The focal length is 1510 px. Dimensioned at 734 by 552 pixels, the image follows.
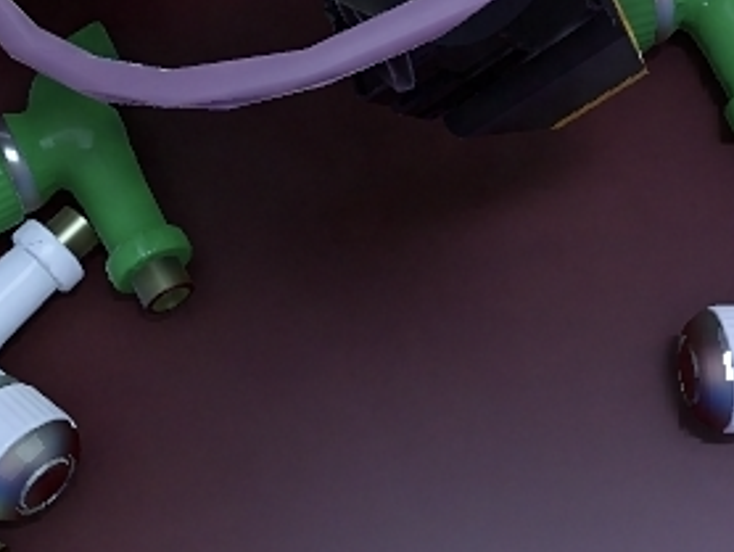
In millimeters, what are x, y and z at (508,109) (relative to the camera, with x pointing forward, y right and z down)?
(424, 40, -47)

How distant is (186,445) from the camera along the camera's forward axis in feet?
1.65

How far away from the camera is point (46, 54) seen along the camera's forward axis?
0.24 m

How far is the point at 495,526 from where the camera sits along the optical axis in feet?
1.59

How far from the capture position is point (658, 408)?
0.49 metres

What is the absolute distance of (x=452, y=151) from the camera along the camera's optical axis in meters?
0.53

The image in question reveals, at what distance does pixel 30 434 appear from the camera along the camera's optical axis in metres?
0.47

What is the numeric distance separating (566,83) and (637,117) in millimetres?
121

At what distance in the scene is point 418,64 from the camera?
15.48 inches

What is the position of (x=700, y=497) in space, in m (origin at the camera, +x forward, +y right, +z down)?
(0.484, 0.106, 0.070)

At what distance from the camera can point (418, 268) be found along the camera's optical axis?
1.700 ft

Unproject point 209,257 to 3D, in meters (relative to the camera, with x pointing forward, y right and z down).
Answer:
(0.525, -0.055, -0.007)

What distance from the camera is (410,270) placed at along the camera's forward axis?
518 mm
